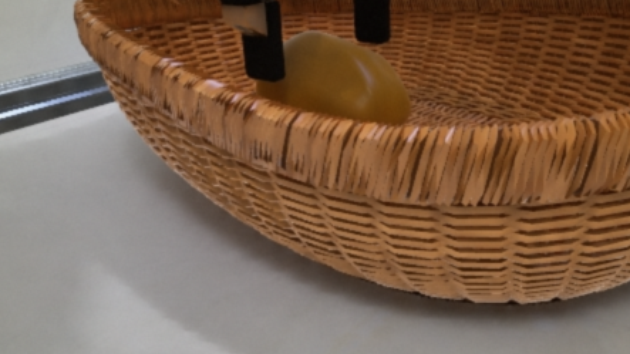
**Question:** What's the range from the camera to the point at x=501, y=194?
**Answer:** 17.1 cm

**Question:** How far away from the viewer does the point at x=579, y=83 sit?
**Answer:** 37.2 cm

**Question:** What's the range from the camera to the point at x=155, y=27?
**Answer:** 40.6 cm

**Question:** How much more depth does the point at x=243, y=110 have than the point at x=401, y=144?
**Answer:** 2.9 cm

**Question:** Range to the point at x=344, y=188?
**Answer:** 19.0 cm

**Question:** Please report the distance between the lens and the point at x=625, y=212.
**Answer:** 18.2 cm

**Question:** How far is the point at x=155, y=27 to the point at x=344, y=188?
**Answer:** 25.9 cm

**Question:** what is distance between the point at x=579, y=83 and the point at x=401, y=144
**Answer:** 23.9 cm

